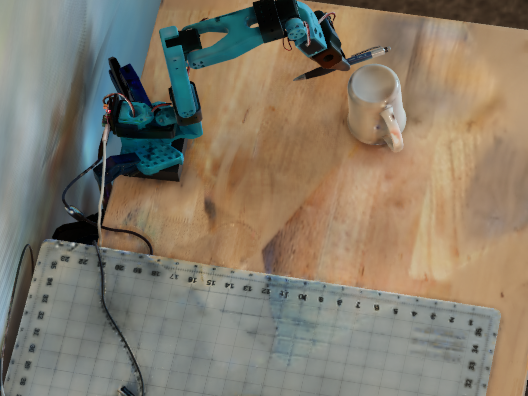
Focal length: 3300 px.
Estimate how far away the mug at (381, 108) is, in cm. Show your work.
Real span: about 7.4 cm
Edge pixels: (349, 108), (403, 108)
Span in the image = 403 - 349 = 54 px
Distance from the camera = focal length * real span / span in the image = 3300 * 7.4 / 54 = 452.2 cm
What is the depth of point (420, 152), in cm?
452.8
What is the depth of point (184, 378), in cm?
439.6
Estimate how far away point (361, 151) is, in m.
4.542
